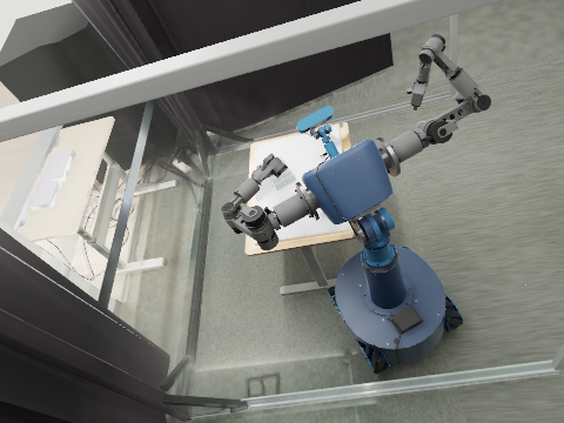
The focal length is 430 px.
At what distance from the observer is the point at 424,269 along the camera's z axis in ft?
7.185

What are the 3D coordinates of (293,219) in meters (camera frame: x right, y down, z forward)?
(0.044, 0.029, 1.646)

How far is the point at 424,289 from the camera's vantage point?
2.130 m

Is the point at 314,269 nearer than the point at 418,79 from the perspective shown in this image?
No

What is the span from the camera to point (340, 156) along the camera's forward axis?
1.596 meters

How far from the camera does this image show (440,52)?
1638 mm

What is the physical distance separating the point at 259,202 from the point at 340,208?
2.588 feet

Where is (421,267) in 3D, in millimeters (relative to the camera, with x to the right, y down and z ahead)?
(714, 286, 2203)

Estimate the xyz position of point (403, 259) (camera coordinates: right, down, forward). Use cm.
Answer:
(63.9, 25.0, 225.8)

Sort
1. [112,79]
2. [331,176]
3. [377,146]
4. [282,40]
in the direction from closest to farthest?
[282,40], [112,79], [331,176], [377,146]

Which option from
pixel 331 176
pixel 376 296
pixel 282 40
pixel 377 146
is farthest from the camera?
pixel 376 296

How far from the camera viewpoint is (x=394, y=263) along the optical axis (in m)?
1.859

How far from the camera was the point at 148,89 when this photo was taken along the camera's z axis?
26.60 inches

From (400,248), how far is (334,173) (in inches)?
35.26

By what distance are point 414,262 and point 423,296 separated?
0.194 meters

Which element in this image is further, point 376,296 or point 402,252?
point 402,252

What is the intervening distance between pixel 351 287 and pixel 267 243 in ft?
2.497

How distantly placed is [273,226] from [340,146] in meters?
0.919

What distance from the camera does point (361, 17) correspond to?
1.946 feet

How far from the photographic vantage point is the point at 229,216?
6.052 ft

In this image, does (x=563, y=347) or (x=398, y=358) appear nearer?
(x=563, y=347)

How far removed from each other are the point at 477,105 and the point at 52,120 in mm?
1551

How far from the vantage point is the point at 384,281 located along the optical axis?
1.904 m
